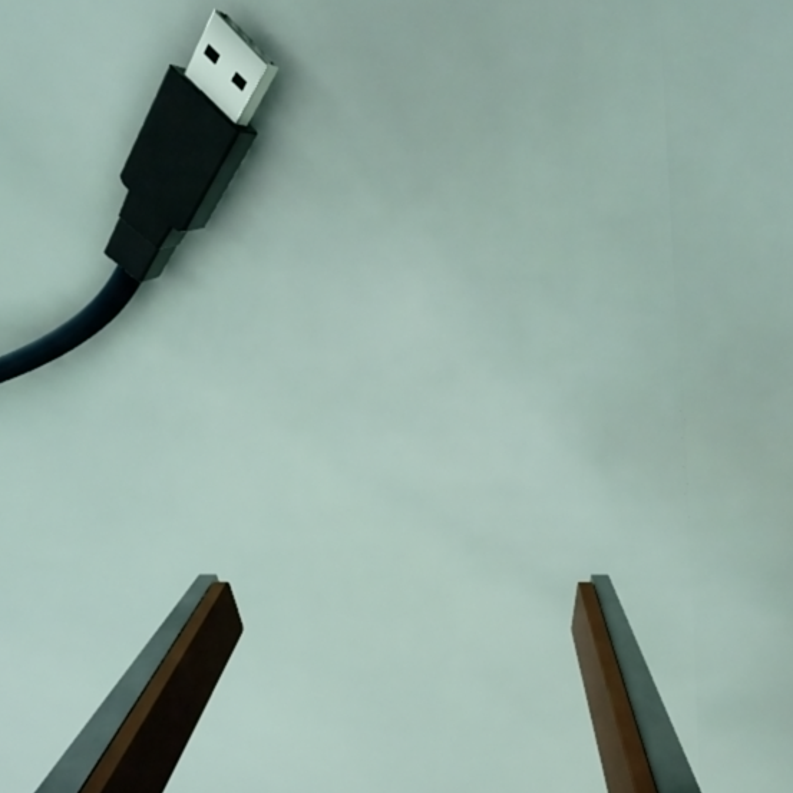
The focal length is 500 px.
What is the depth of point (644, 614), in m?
0.18
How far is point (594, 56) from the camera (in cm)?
9.7
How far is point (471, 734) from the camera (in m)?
0.22
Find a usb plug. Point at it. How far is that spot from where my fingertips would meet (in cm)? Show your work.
Where the fingertips would meet: pixel (405, 606), depth ≈ 11.0 cm
Usb plug: pixel (233, 79), depth ≈ 9.4 cm
Ahead = object depth - fingertip depth = 9.4 - 11.0 = -1.6 cm
Right of the fingertips ≈ -3.1 cm
Down from the fingertips ≈ -10.4 cm
Distance = sqrt(ahead^2 + right^2 + down^2) = sqrt((-1.6)^2 + (-3.1)^2 + (-10.4)^2) = 11.0 cm
